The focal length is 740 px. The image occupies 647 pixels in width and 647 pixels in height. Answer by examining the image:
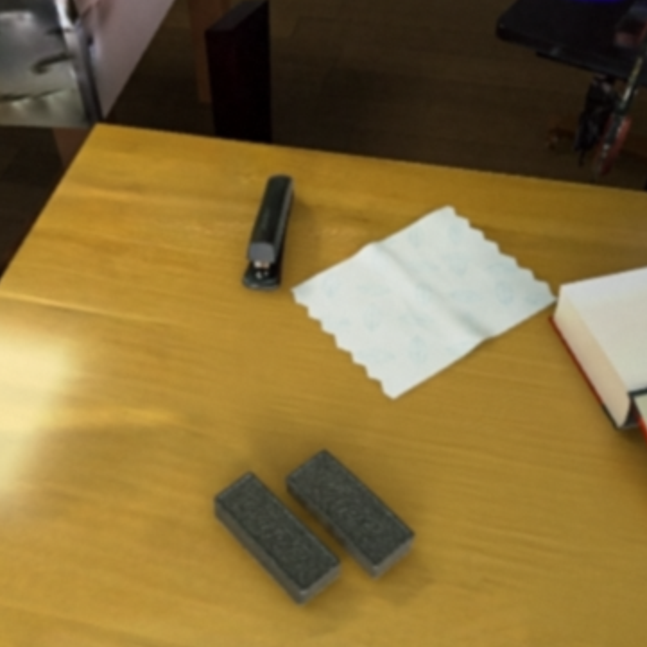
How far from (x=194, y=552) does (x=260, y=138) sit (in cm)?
159.2

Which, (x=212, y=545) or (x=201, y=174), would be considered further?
(x=201, y=174)

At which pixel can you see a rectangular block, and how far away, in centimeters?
[294,551], 63.1 centimeters

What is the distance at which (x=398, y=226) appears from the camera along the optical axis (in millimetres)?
959

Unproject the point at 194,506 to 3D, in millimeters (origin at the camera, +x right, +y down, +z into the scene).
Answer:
(-124, 176, 688)

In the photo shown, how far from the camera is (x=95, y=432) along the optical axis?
2.431 ft

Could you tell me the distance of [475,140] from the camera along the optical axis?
7.790ft

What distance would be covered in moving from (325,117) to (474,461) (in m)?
1.883

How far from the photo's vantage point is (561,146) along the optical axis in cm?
235.9

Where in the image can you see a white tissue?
[457, 284]

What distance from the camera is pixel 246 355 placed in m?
0.815

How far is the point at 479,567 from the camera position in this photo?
65.7 centimetres

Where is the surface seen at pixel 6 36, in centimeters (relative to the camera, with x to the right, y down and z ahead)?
(-57.6, -50.7, 140.0)

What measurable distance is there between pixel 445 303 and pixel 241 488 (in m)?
0.337

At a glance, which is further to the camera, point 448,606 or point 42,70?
point 42,70

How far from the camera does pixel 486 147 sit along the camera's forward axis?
235.1 cm

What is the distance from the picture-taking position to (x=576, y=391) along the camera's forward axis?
2.607 feet

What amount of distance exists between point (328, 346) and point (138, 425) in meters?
0.224

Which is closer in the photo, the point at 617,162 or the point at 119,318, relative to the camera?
the point at 119,318
